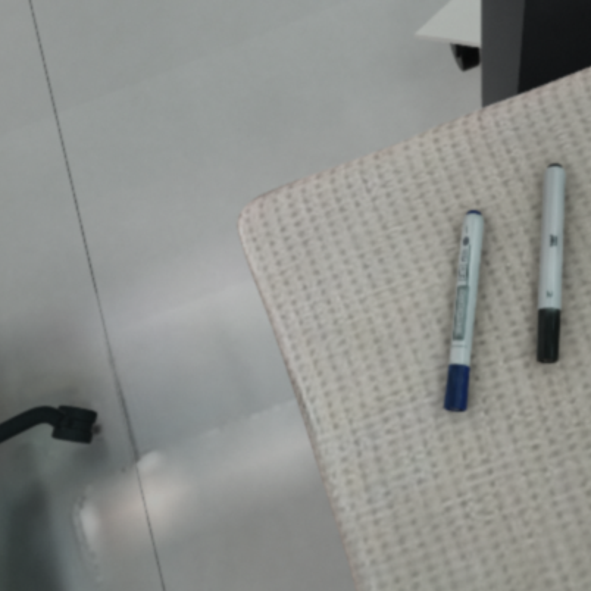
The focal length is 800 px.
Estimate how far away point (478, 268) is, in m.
0.558
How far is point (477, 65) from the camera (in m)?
1.366
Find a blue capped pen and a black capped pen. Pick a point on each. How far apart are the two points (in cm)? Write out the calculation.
Blue capped pen: pixel (468, 291), depth ≈ 55.0 cm
Black capped pen: pixel (550, 200), depth ≈ 55.8 cm
Offset across the image ≈ 8.7 cm
Depth offset = 55.8 - 55.0 = 0.8 cm
Distance = √(offset across the image² + depth offset²) = √(8.7² + 0.8²) = 8.7 cm
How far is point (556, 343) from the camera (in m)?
0.538
